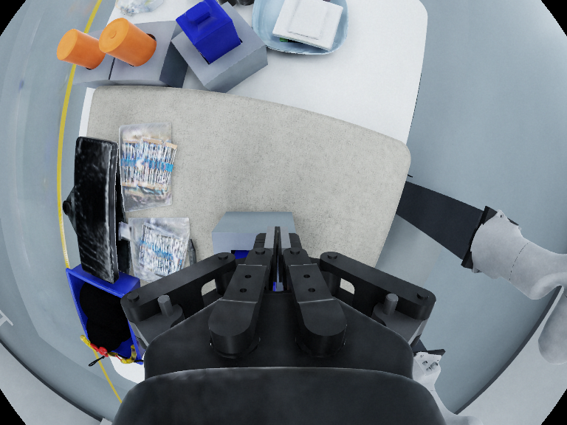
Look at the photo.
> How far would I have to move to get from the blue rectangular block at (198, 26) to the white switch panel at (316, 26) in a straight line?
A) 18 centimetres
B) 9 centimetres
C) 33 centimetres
A)
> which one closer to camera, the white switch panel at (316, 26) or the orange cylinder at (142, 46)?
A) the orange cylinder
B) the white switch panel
A)
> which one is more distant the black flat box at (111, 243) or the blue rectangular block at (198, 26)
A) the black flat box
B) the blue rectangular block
A)
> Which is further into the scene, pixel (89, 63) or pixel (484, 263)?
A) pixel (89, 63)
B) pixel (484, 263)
B)
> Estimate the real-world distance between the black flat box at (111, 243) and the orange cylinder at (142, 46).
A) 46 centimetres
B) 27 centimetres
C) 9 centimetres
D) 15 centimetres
B)
